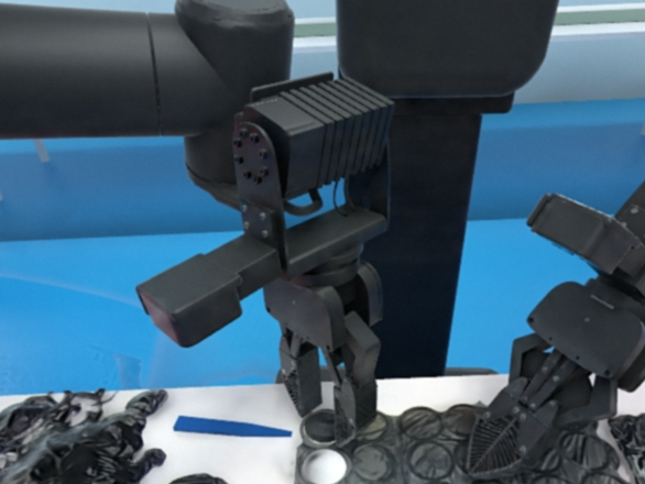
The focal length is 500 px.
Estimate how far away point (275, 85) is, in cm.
29.2
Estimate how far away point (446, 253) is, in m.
0.688
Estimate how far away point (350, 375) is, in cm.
37.2
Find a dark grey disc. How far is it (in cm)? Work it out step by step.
Location: (375, 463)
Edge pixels: (359, 449), (389, 479)
Apparent size = sqrt((389 - 359)^2 + (479 - 449)^2) = 42 px
True size: about 3.7 cm
Depth = focal length * true size / apparent size = 500 * 3.7 / 42 = 44.0 cm
